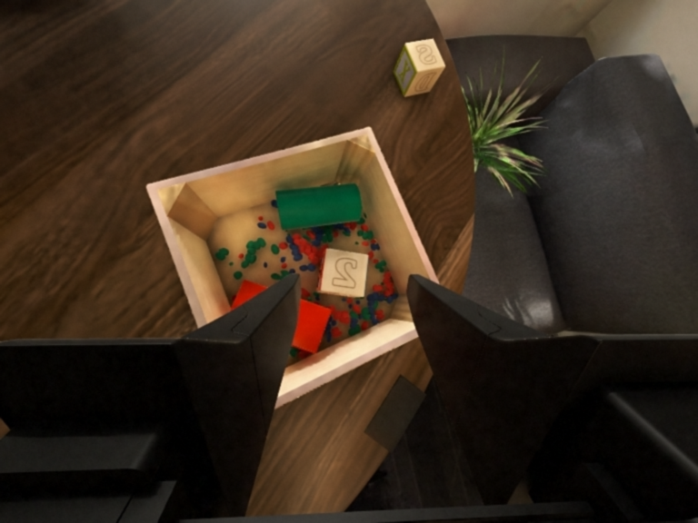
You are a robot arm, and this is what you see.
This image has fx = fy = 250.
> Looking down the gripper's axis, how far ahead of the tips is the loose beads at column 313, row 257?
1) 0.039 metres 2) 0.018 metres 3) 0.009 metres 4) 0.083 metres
4
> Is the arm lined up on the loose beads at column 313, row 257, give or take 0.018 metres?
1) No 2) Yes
1
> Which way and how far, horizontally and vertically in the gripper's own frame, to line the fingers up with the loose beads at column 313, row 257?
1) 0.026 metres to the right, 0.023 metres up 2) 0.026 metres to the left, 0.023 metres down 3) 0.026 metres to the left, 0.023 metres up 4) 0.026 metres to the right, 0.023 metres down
2
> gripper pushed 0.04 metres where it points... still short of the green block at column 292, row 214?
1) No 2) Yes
2
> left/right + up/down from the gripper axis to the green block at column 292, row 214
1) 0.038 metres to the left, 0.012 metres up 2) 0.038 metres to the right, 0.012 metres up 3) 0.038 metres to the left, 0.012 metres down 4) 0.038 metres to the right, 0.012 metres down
1
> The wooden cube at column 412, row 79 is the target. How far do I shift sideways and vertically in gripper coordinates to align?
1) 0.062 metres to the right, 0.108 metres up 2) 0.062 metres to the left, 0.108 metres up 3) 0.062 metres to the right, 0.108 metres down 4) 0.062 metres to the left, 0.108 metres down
1
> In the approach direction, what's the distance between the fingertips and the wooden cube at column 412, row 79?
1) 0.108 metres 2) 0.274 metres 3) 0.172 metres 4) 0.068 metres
3
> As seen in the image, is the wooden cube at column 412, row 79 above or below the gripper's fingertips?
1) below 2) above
2
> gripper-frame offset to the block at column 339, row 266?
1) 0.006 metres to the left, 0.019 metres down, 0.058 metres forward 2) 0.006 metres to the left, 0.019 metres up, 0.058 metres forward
1
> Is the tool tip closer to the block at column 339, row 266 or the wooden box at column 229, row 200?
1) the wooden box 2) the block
2
